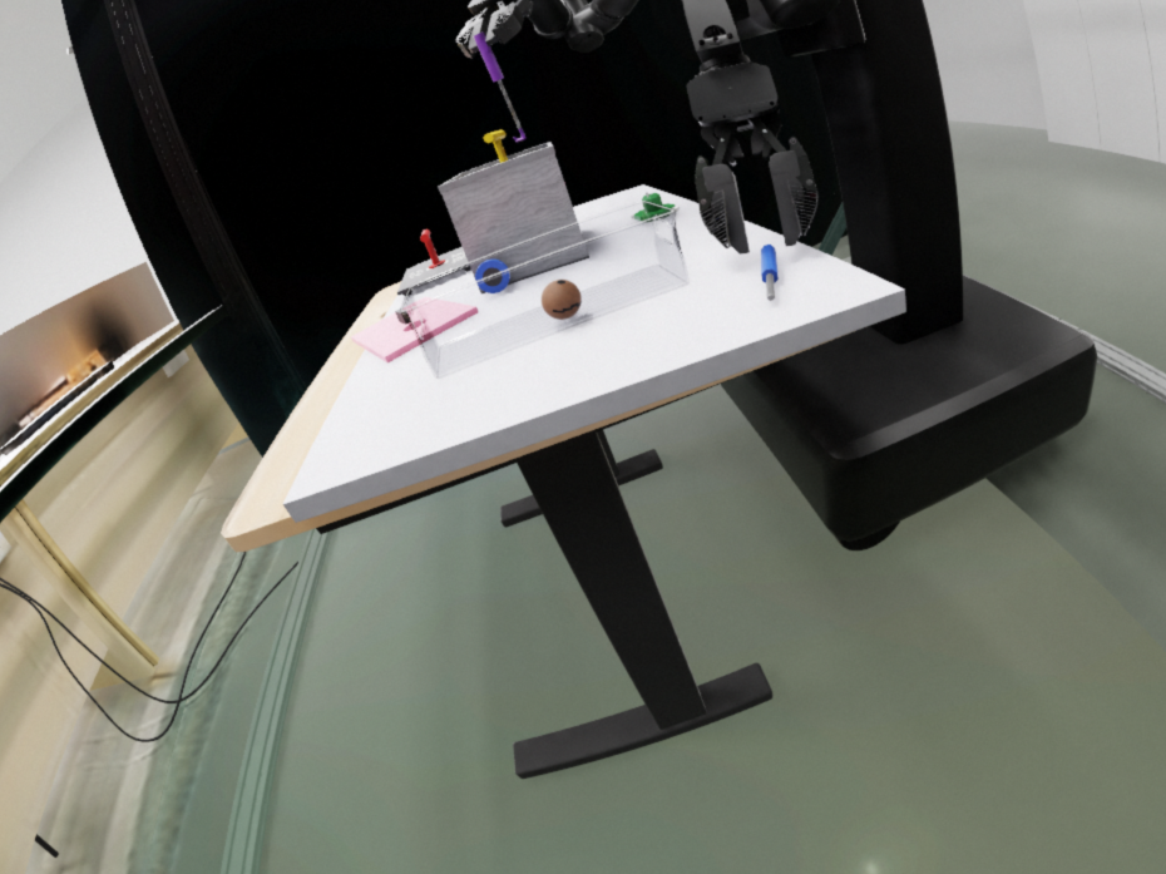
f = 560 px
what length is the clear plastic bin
24 centimeters
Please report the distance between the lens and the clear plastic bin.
48 centimeters
